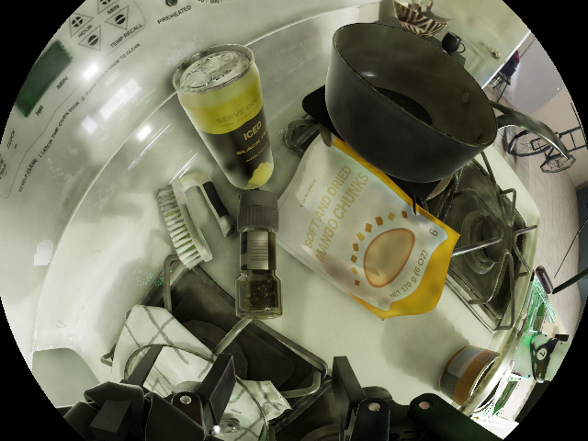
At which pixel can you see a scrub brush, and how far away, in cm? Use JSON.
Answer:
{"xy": [191, 253], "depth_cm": 18.4}

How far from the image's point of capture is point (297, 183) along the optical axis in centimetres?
21.6

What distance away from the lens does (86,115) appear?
0.071m

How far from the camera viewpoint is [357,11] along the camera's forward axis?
222mm

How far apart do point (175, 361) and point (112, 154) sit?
0.179 meters

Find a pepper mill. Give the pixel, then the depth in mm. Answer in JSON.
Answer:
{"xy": [256, 220], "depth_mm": 184}

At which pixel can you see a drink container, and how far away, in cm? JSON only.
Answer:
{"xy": [220, 120], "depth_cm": 11.4}

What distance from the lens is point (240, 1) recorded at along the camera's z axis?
93mm

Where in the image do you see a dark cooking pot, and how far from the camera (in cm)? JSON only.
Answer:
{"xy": [375, 138], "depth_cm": 13.7}

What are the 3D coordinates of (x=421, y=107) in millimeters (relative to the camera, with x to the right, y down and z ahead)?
(161, -143, 204)

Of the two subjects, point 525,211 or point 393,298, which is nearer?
point 393,298

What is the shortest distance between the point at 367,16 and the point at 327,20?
2.562 feet

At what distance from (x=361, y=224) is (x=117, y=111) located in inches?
7.95

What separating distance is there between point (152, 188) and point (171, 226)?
59mm

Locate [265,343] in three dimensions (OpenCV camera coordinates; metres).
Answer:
(-0.032, 0.142, 0.212)

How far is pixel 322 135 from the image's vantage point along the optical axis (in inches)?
7.97

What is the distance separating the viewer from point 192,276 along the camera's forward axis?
22.3cm

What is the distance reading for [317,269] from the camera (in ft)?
0.671

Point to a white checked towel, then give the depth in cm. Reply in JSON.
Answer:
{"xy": [138, 326], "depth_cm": 15.0}

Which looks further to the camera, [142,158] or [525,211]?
[525,211]

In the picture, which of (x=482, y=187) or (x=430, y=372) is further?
(x=482, y=187)

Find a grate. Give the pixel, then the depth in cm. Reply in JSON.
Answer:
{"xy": [497, 273], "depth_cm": 17.3}

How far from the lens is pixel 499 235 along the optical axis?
18.5 centimetres
